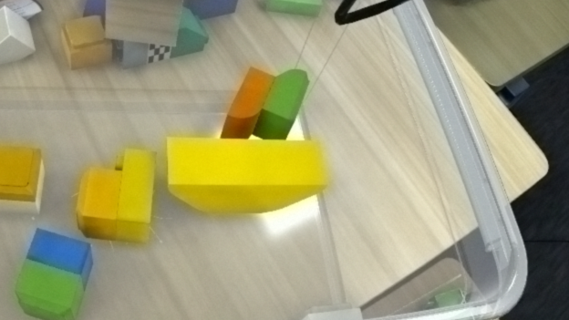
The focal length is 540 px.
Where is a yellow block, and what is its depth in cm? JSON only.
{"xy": [130, 195], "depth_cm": 30.4}
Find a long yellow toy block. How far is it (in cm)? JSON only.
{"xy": [259, 167], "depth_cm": 32.1}
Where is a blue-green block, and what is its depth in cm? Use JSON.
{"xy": [46, 272], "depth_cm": 26.6}
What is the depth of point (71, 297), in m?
0.261
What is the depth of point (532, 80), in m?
1.893
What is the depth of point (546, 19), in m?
0.715
